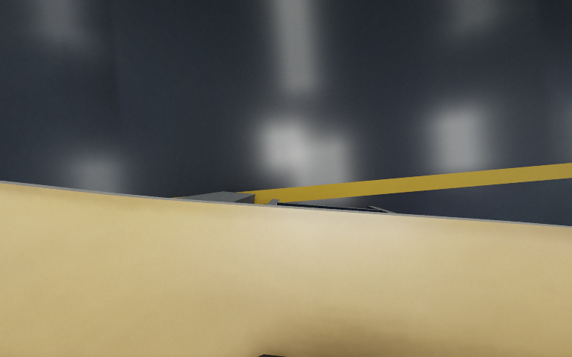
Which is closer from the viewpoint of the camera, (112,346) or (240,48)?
(112,346)

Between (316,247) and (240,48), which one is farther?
(240,48)

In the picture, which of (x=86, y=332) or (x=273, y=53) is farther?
(x=273, y=53)

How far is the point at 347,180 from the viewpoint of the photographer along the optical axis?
48.69 inches

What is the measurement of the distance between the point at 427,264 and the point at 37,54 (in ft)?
5.810

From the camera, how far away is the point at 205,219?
0.078 m

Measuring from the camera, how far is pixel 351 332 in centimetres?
7.7

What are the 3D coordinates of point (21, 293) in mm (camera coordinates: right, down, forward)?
(-72, 31, 79)

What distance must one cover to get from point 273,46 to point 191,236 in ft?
4.315

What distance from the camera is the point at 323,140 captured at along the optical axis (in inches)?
48.91

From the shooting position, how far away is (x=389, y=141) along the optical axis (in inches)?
48.48

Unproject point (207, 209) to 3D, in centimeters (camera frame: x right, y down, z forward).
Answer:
(-2.1, 0.8, 7.8)

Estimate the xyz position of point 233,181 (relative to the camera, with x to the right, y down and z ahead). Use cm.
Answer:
(-22.8, 1.1, 125.6)

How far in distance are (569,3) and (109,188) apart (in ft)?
6.927

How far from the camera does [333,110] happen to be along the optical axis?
1.242 metres

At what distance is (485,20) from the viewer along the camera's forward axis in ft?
4.004

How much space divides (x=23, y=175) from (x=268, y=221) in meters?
1.685

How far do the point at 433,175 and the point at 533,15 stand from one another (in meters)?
0.788

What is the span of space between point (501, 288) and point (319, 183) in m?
1.168

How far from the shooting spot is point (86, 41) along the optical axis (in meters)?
1.287

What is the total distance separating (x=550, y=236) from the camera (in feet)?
0.252
